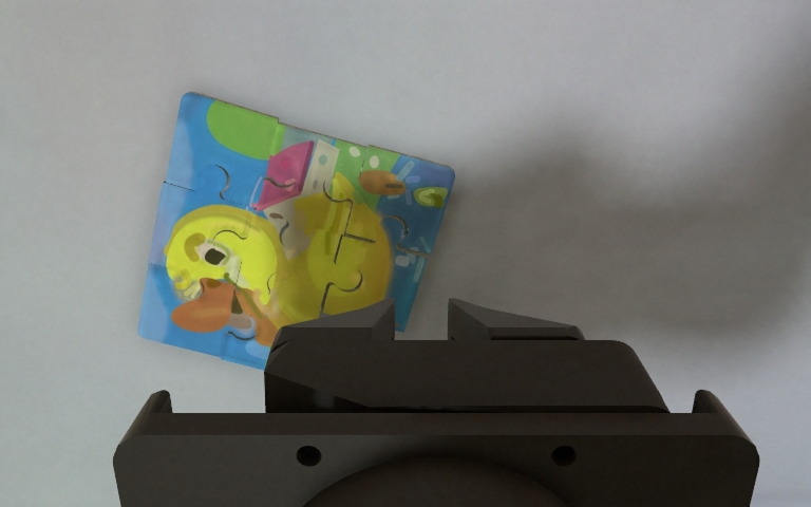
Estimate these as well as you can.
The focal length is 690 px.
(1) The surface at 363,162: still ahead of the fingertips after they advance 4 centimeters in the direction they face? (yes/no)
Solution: No
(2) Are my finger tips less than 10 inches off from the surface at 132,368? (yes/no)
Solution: Yes
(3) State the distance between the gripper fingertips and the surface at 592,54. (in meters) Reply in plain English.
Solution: The gap from the gripper tips to the surface at 592,54 is around 0.09 meters.
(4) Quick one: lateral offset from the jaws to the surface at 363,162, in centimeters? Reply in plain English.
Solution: Taken left-right from the claw, the surface at 363,162 is located 2 centimeters to the left.
